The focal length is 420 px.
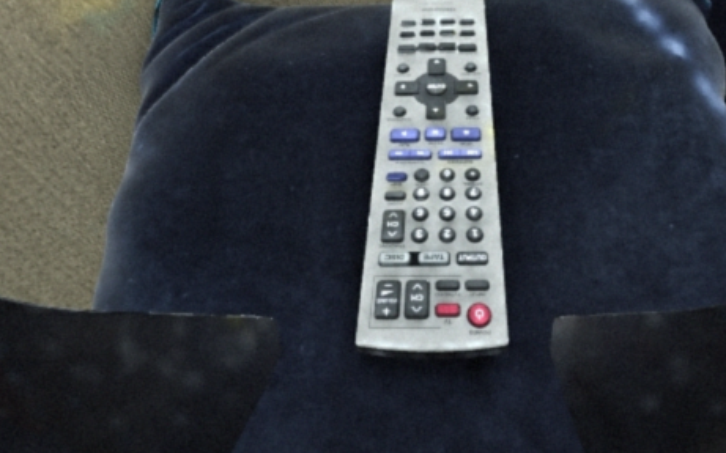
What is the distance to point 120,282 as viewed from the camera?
8.70 inches

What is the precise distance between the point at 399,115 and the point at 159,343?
13.3cm

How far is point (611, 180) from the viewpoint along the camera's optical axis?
15.5cm

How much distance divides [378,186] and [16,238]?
1.137 feet

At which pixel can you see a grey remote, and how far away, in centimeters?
(435, 299), 14.2 centimeters

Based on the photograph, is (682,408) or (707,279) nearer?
(682,408)

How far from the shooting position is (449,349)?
0.134 m

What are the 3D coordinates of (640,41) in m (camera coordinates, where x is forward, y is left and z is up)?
(0.199, -0.153, 0.102)

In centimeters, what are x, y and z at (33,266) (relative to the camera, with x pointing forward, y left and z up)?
(39.9, 25.0, -2.8)

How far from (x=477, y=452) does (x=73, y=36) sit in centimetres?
38.3

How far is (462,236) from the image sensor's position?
0.150 m

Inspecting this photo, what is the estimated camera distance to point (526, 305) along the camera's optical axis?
148 millimetres

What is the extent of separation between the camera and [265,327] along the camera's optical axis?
11.4 centimetres

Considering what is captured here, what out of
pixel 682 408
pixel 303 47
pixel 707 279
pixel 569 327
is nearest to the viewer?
pixel 682 408

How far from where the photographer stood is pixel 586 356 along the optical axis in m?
0.082

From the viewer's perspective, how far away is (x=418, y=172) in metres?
0.165

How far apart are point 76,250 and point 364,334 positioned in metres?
0.340

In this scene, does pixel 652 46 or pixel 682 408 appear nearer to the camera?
pixel 682 408
